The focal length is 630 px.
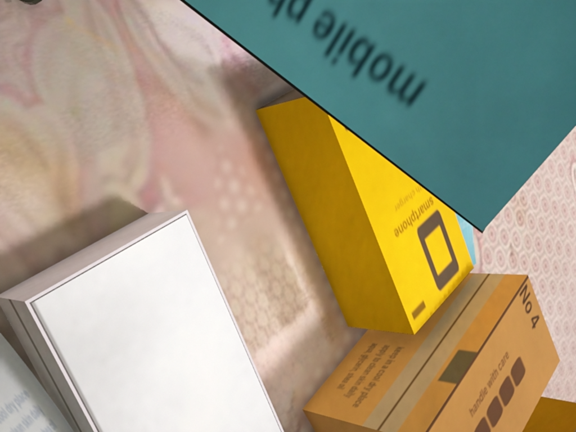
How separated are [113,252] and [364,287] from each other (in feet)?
0.62

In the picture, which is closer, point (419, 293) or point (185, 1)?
point (185, 1)

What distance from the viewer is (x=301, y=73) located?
0.14 metres

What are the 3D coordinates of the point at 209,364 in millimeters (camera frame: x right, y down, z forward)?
(-41, 78, 331)

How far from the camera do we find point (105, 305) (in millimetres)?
294

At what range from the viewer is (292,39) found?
13.7 cm

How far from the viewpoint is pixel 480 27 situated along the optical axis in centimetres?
12.0

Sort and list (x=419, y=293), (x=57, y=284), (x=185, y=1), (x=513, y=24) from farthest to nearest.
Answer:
(x=419, y=293) → (x=57, y=284) → (x=185, y=1) → (x=513, y=24)

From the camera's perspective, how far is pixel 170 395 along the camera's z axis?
1.033ft

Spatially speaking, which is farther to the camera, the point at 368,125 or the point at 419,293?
the point at 419,293

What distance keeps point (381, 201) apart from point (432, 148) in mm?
271

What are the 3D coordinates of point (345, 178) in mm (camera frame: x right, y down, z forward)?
(35, -23, 387)

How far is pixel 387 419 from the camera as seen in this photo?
0.38 metres

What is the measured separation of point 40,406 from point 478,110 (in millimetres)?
259

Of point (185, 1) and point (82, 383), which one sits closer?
point (185, 1)

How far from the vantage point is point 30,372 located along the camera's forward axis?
0.30 meters

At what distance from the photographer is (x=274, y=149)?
417mm

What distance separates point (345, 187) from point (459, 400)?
0.484 feet

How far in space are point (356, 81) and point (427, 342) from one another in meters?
0.33

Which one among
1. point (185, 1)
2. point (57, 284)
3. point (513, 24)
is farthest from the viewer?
point (57, 284)

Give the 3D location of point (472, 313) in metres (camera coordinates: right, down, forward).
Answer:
(0.128, 0.067, 0.435)

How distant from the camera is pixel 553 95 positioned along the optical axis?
11.7 cm

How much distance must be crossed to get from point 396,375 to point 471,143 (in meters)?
0.31
